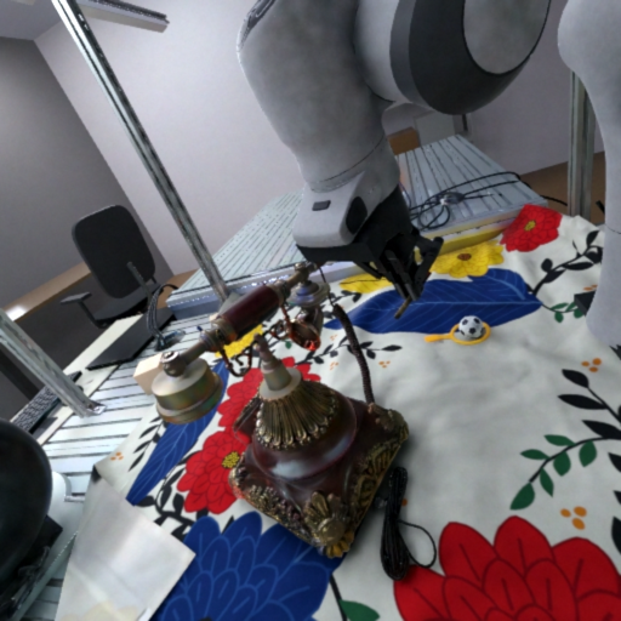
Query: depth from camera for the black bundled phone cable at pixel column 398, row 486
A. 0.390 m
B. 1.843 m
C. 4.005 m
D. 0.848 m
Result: A.
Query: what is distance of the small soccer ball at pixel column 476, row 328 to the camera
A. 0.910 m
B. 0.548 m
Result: B.
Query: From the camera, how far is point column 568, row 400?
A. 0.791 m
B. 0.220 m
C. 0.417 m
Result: C.
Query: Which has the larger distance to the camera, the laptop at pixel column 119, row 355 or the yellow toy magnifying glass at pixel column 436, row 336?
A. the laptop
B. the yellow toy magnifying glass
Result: A.
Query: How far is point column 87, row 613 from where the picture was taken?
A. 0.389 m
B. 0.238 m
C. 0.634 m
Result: A.
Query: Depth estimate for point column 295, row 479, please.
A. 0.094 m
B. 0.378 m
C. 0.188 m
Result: B.
